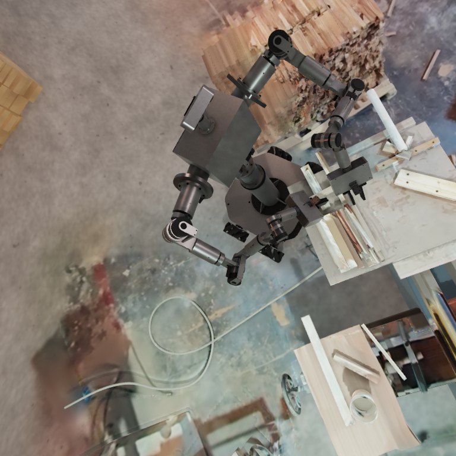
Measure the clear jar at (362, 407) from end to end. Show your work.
True size: about 15.8 cm
Edges: (355, 390), (369, 424)
Size in the image = sqrt((369 - 355)^2 + (424 - 390)^2) = 37 px
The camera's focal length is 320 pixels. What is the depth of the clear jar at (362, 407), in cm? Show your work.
Depth = focal length * true size / size in the image = 320 * 15.8 / 37 = 136.6 cm
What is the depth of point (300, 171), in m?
2.038
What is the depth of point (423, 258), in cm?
124.9
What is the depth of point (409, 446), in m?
1.423
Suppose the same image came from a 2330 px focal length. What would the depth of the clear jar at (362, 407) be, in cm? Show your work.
Depth = focal length * true size / size in the image = 2330 * 15.8 / 37 = 995.0 cm
